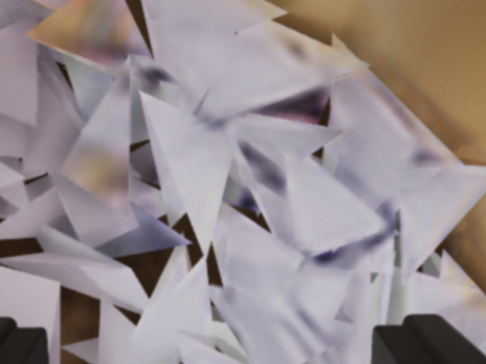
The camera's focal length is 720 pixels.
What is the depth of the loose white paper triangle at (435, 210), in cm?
12.2
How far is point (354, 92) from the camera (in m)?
0.120
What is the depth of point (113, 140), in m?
0.113
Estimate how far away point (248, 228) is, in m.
0.122
